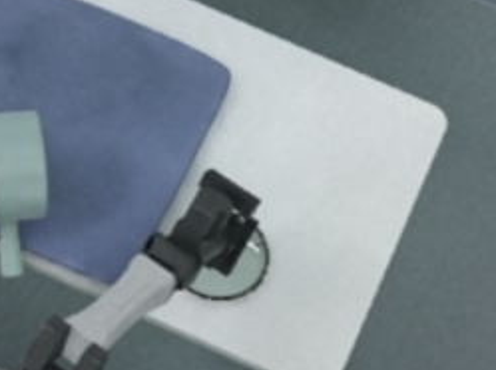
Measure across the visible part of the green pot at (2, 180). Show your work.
Physical size: about 25.2 cm
Edge pixels: (6, 113), (21, 274)
Size in the image = sqrt((21 - 6)^2 + (274 - 113)^2) = 162 px
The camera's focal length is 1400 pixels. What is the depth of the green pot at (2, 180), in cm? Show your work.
Distance from the camera = focal length * physical size / size in the image = 1400 * 25.2 / 162 = 217.8 cm
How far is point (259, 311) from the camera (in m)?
2.20
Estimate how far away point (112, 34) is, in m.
2.42
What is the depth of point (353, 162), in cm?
238.5
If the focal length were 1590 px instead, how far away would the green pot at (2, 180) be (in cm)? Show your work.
Distance from the camera = focal length * physical size / size in the image = 1590 * 25.2 / 162 = 247.3 cm
